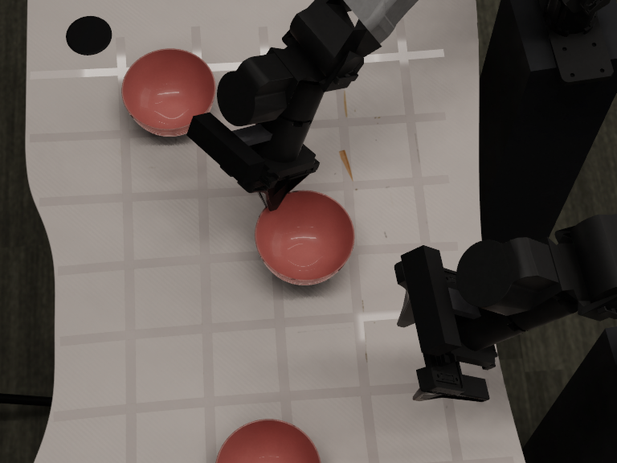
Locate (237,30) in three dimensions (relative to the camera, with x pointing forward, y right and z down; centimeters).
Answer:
(165.3, -9.4, -26.6)

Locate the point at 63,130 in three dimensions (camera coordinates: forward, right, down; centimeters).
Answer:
(159.0, -31.1, -12.8)

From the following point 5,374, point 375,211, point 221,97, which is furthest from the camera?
point 5,374

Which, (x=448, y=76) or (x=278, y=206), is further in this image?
(x=448, y=76)

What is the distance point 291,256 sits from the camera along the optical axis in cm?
150.4

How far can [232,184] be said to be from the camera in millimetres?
1562

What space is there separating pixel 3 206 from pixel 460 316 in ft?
4.549

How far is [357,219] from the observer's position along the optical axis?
5.069ft

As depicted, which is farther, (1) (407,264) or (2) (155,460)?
(2) (155,460)

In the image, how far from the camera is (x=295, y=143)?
4.464 ft

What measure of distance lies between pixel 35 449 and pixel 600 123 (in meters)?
1.081

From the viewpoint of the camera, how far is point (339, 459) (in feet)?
4.671

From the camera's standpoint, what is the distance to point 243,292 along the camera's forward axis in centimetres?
150.4

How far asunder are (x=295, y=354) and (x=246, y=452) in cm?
13.4

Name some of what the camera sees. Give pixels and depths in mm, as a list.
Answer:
- pink bowl (311,221): 1511 mm

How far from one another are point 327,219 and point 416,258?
0.426m

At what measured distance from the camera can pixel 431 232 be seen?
1.539m

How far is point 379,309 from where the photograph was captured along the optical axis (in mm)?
1498
